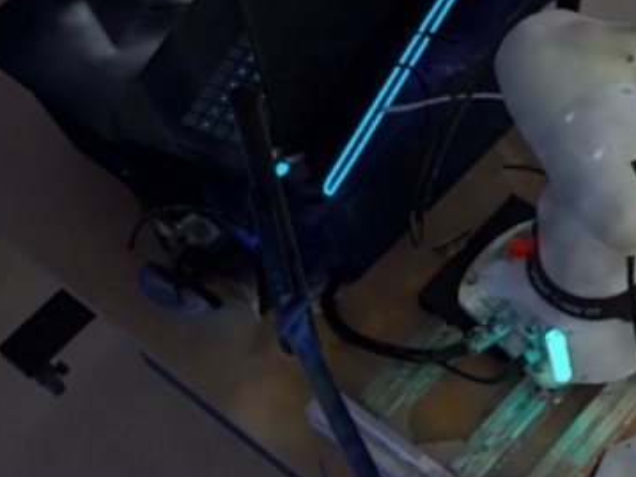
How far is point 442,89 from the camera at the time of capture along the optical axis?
1.69m

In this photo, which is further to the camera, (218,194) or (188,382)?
(188,382)

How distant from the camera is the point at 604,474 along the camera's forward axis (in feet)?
4.65

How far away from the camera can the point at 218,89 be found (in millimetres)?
1679

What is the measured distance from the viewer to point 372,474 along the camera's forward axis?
1172 millimetres

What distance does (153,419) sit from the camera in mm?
2649

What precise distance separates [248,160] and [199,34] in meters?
0.40

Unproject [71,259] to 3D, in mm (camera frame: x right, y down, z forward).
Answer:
(-290, 26, 1885)

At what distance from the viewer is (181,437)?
2.62 m

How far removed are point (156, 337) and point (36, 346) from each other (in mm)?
808

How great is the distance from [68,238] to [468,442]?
57.3 centimetres

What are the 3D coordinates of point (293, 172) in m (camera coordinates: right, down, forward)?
(-0.025, -0.066, 1.605)

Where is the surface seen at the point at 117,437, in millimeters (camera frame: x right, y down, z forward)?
(-333, 331, 2641)

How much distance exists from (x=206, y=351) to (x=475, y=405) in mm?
314

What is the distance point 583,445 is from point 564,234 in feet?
0.92

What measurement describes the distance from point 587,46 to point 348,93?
34.7 centimetres

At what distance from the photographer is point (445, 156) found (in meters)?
1.80

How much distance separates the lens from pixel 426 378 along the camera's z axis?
168.9cm

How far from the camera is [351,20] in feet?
5.28
